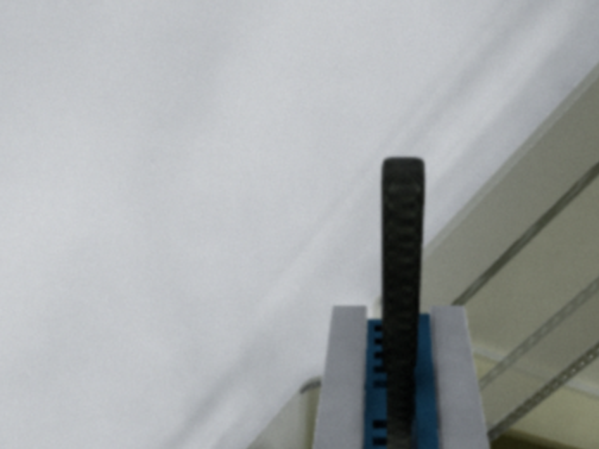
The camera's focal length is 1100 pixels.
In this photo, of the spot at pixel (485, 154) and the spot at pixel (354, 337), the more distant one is the spot at pixel (485, 154).
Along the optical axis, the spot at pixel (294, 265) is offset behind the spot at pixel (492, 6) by 7.4 centimetres.
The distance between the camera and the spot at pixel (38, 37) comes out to 26.9 centimetres.
